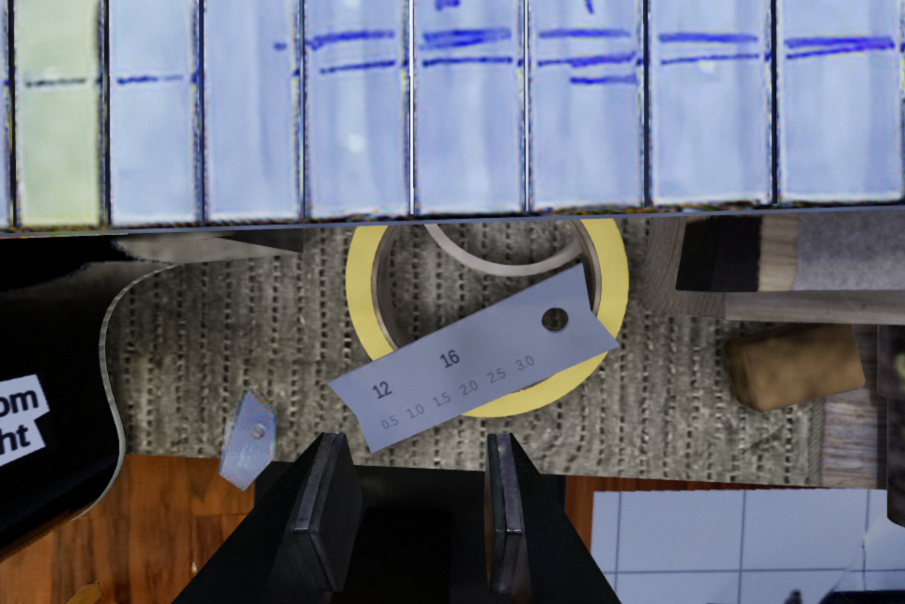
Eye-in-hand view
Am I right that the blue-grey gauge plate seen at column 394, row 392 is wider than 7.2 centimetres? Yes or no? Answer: No.
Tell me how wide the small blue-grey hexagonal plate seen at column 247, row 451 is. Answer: Approximately 2.1 centimetres.
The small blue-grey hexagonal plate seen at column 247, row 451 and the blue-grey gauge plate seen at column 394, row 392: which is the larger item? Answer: The blue-grey gauge plate.
